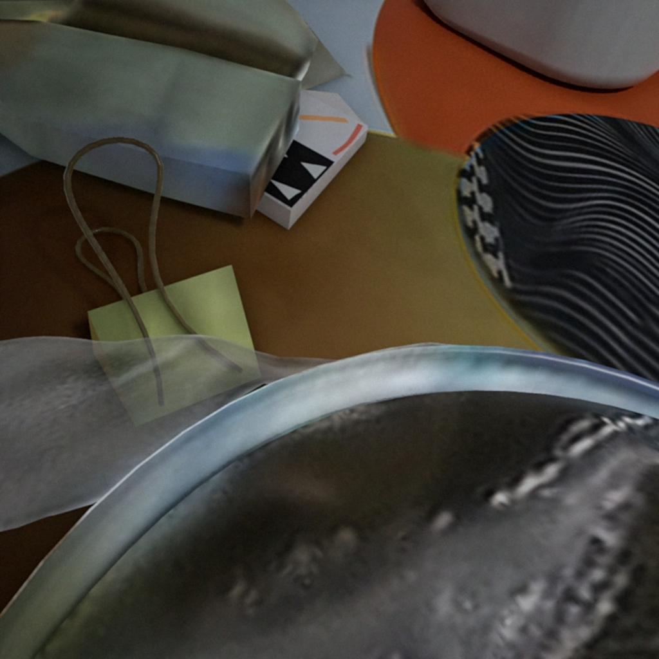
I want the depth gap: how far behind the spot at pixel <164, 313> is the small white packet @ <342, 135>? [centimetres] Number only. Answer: 7.6
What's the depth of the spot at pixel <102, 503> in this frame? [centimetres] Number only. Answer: 9.1
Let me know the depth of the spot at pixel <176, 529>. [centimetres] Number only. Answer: 9.5
